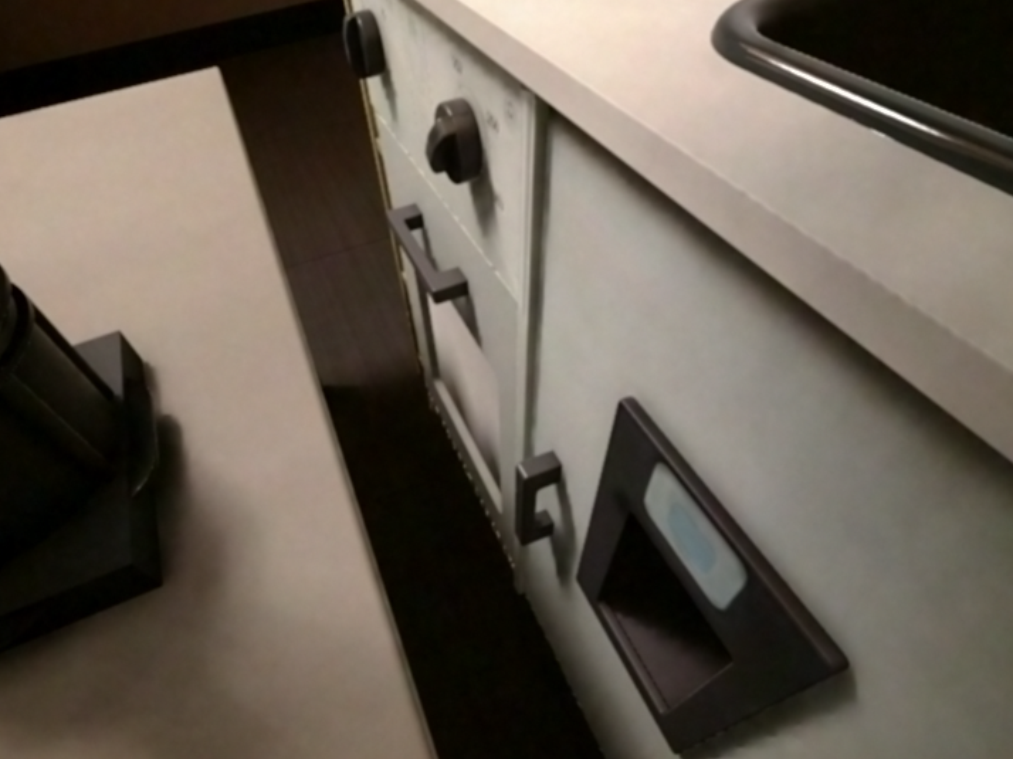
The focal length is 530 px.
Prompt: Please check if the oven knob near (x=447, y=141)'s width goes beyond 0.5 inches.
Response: yes

